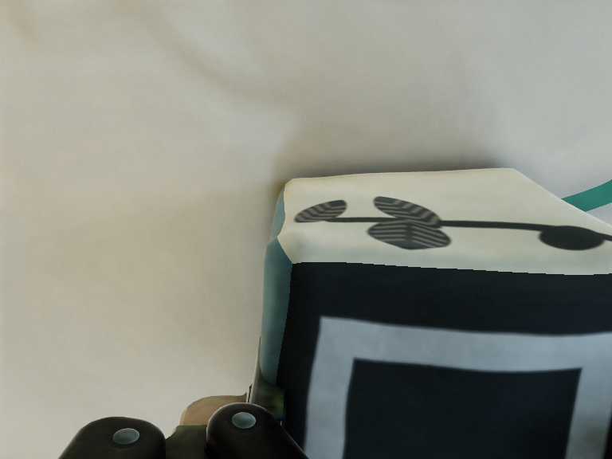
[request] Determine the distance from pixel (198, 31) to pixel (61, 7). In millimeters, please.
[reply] About 38 millimeters apart.
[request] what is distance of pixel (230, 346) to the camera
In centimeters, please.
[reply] It's about 21.7 centimeters away.
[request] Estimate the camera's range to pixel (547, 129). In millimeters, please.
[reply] That's 199 millimeters.
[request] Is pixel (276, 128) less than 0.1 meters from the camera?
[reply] No
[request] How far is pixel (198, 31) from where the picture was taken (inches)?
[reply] Looks like 7.5 inches.
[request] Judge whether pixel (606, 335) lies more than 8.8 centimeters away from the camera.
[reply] Yes
